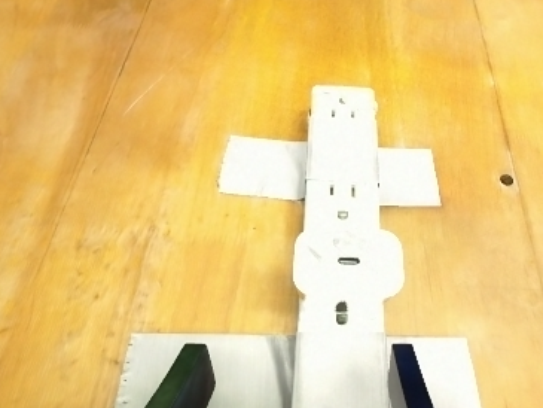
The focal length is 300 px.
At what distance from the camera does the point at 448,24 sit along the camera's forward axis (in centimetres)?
26.6

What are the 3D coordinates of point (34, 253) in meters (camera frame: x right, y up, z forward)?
(-0.134, -0.034, 0.214)

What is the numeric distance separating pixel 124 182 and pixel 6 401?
13.2cm

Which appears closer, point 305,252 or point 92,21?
point 305,252

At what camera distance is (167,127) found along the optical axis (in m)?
0.250

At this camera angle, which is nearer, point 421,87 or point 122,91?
point 421,87

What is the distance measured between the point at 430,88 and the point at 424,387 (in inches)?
9.28

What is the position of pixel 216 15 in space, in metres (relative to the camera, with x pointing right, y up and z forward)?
(-0.038, 0.165, 0.306)

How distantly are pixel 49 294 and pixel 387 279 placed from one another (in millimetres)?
194

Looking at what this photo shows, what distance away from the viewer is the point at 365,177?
0.169 meters

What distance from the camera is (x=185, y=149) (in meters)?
0.237

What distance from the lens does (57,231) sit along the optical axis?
0.721 feet

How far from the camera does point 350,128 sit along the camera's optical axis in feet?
0.616

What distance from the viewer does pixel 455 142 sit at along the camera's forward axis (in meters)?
0.205

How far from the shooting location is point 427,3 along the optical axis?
0.927 feet

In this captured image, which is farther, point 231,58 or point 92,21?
point 92,21

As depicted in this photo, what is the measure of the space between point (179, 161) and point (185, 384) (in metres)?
0.167
